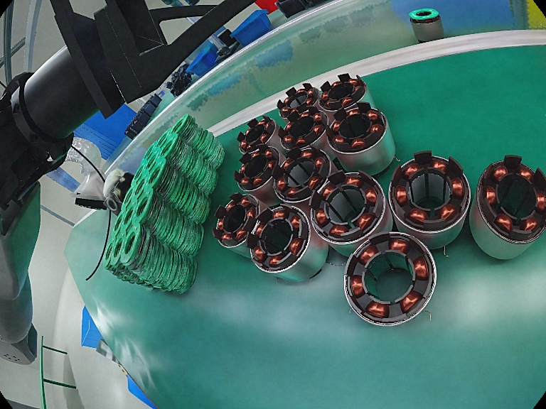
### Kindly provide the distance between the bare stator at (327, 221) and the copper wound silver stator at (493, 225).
89 mm.

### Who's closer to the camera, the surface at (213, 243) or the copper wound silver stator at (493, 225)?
The copper wound silver stator at (493, 225).

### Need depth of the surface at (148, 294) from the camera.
269 mm.

